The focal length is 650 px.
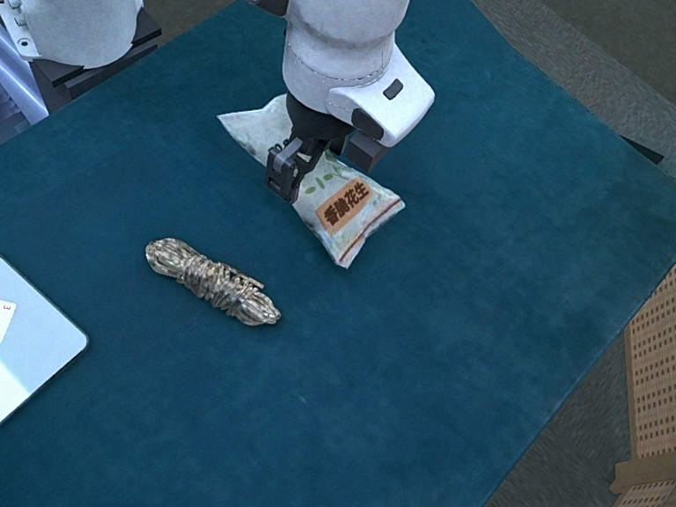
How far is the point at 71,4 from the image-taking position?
0.796 metres

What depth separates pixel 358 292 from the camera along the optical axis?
0.814 meters

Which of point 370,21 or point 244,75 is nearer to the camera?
point 370,21

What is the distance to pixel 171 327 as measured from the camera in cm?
75.7

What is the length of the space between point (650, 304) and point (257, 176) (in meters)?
1.055

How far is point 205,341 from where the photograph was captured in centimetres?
75.7

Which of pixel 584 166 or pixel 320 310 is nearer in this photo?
pixel 320 310

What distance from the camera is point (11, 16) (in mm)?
884

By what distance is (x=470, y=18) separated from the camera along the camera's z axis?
1.042 meters

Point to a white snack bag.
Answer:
(363, 204)

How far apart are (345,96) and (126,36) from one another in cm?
50.2

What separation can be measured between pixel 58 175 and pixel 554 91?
2.386 feet

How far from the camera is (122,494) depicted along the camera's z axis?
0.677m

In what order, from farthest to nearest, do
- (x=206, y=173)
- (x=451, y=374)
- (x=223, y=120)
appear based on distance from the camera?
(x=206, y=173)
(x=451, y=374)
(x=223, y=120)

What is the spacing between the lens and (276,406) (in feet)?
2.427

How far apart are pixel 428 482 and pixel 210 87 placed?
0.588m

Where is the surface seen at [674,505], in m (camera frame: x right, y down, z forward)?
(0.613, 0.459, 1.188)

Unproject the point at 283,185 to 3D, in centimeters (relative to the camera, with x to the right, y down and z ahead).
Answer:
(-5.2, -6.5, 62.4)
